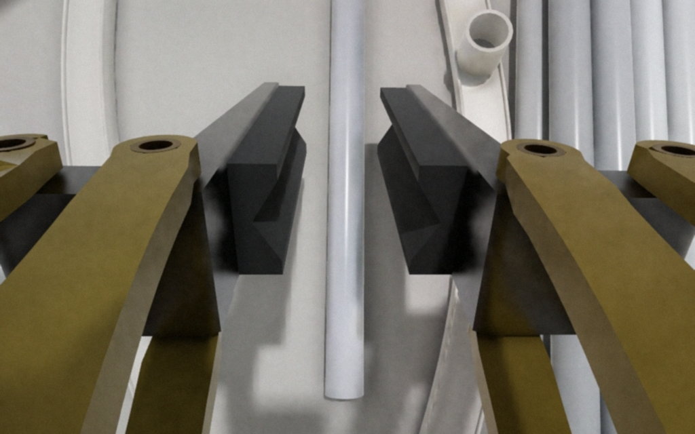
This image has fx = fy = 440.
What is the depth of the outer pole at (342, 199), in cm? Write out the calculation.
True span ≈ 1.2 cm
Opposite edges: (328, 199), (364, 199)
Apparent span = 364 − 328 = 36 px
Distance from the camera = focal length × true span / apparent span = 440 × 1.2 / 36 = 14.7 cm
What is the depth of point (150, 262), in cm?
3.4
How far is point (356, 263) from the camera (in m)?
0.137
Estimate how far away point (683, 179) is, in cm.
4.9
